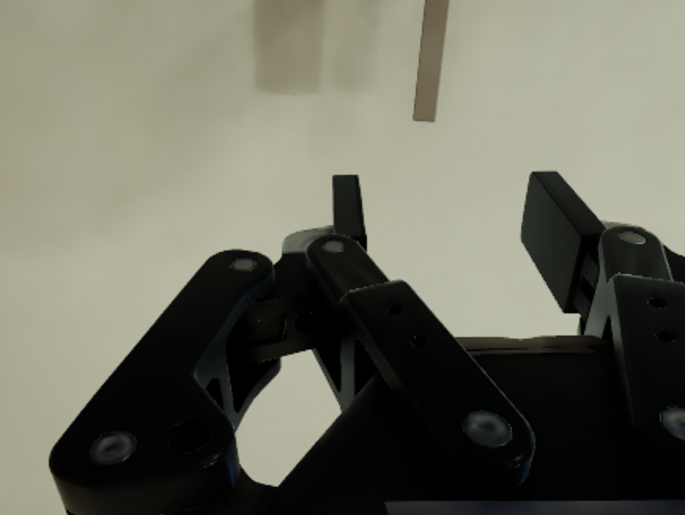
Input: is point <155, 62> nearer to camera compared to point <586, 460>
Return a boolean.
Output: False
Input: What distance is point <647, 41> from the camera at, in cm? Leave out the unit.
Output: 34.1
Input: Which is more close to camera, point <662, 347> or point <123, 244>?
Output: point <662, 347>
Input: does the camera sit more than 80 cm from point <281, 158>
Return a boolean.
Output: False
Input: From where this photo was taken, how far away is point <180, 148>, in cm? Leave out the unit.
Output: 40.7
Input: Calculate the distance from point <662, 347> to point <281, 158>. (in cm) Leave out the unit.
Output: 33.4
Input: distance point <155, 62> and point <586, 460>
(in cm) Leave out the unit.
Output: 36.9
